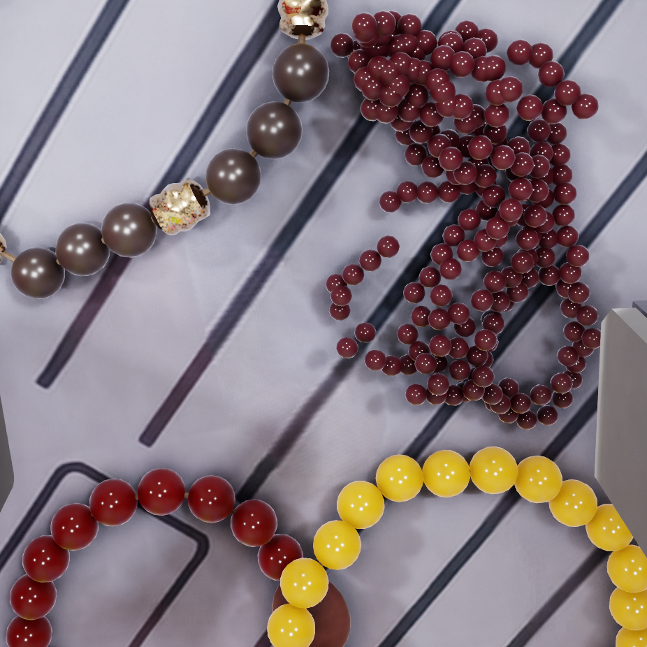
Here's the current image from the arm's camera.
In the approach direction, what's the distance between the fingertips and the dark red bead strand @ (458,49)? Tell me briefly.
4.9 cm from the fingertips.
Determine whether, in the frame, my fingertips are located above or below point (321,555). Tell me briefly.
In the frame, the fingertips are above point (321,555).
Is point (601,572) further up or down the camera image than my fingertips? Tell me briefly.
In the camera image, point (601,572) appears further down.
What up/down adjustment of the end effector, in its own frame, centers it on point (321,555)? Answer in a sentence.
For the arm to point straight at point (321,555), its up/down shift in the gripper frame is 5.0 cm down.
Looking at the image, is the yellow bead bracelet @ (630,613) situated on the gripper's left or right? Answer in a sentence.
Pretty sure it's right.
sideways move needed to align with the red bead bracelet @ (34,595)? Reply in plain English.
Roughly 4.2 cm to the left for the red bead bracelet @ (34,595).
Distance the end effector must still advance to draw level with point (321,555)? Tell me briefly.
Looks like 4.6 cm.
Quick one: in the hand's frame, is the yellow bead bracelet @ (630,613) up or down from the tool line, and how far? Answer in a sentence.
The up/down offset of the yellow bead bracelet @ (630,613) from the tool axis, in gripper coordinates, is 6.3 cm down.
